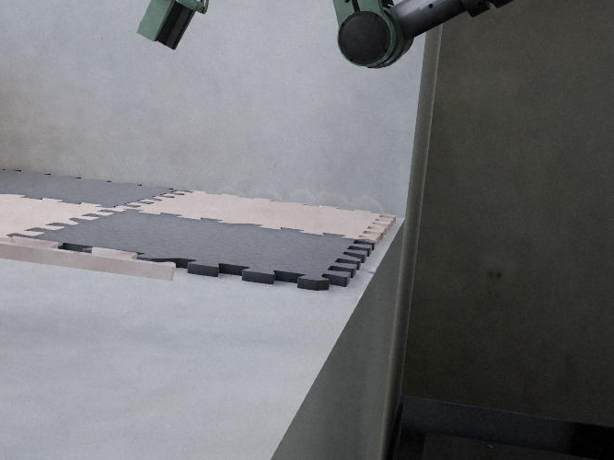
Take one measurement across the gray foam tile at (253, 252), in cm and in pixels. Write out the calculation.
True size ≈ 28.3 cm
Edge pixels: (59, 229), (360, 266)
Size in the image = √((360 − 59)² + (266 − 229)²) = 303 px
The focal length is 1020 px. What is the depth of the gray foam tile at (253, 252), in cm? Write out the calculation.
Depth = focal length × true size ÷ size in the image = 1020 × 28.3 ÷ 303 = 95.3 cm
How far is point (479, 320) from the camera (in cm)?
213.5
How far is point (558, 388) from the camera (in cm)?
211.2
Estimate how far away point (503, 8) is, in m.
2.077
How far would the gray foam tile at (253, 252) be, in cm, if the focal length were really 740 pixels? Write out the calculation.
Depth = focal length × true size ÷ size in the image = 740 × 28.3 ÷ 303 = 69.1 cm
